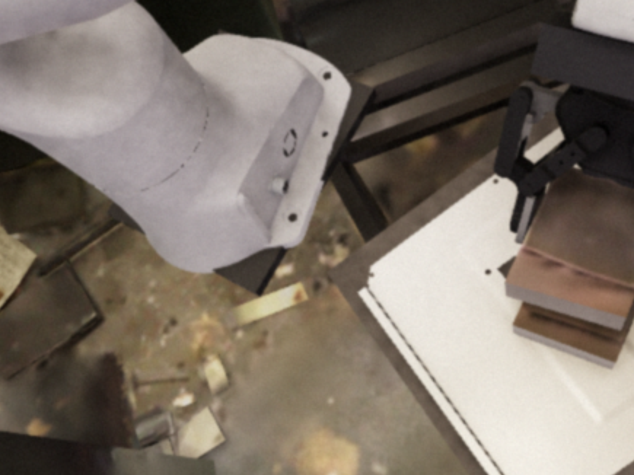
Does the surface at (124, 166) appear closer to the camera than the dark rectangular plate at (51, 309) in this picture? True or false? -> True.
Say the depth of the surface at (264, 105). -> 0.582 metres.
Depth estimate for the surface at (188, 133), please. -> 0.506 metres.
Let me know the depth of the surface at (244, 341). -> 1.287 metres.
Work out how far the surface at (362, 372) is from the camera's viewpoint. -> 1.212 metres.
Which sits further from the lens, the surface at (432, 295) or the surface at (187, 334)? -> The surface at (187, 334).
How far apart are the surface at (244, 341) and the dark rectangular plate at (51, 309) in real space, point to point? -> 0.392 metres.
